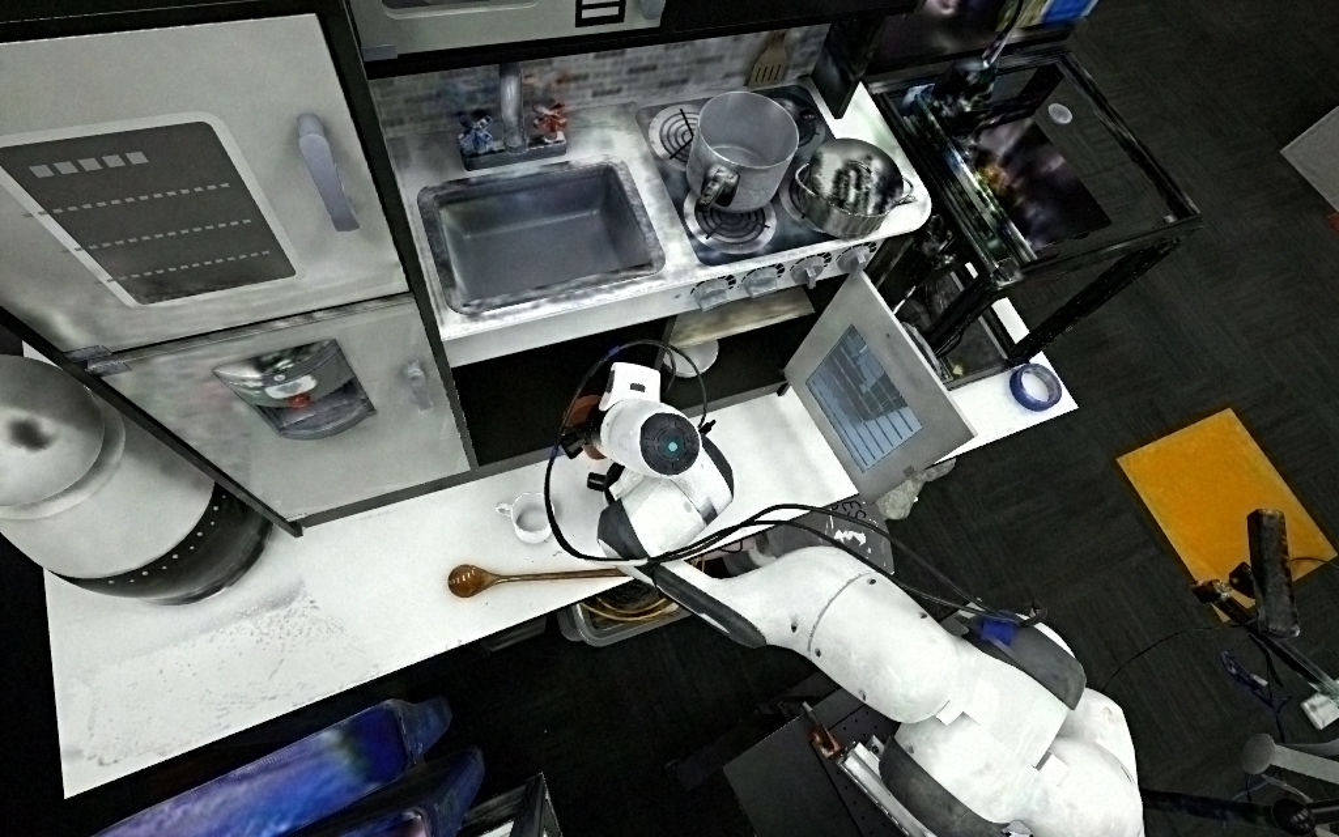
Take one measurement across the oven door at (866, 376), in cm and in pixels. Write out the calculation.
Real size ≈ 28.8 cm
Edge pixels: (825, 311), (925, 469)
Size in the image = √((925 − 825)² + (469 − 311)²) = 187 px
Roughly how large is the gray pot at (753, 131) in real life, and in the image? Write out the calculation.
Real size ≈ 14.2 cm
Edge pixels: (729, 212), (756, 94)
Size in the image = √((756 − 729)² + (212 − 94)²) = 121 px
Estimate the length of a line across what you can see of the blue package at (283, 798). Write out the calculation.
Real size ≈ 9.9 cm
Edge pixels: (264, 756), (298, 830)
Size in the image = √((298 − 264)² + (830 − 756)²) = 81 px
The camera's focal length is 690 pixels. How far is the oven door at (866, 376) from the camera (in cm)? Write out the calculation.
Depth = focal length × real size ÷ size in the image = 690 × 28.8 ÷ 187 = 106.3 cm
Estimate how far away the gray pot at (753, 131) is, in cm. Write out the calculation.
Depth = focal length × real size ÷ size in the image = 690 × 14.2 ÷ 121 = 81.0 cm
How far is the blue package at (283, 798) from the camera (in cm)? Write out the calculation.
Depth = focal length × real size ÷ size in the image = 690 × 9.9 ÷ 81 = 84.3 cm
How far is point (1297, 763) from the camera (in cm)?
96.4
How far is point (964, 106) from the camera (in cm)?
101.5
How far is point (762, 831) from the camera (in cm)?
112.9
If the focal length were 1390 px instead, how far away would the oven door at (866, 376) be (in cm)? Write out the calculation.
Depth = focal length × real size ÷ size in the image = 1390 × 28.8 ÷ 187 = 214.1 cm
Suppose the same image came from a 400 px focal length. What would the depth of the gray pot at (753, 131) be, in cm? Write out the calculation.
Depth = focal length × real size ÷ size in the image = 400 × 14.2 ÷ 121 = 46.9 cm
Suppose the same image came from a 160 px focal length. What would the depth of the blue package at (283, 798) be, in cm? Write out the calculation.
Depth = focal length × real size ÷ size in the image = 160 × 9.9 ÷ 81 = 19.6 cm
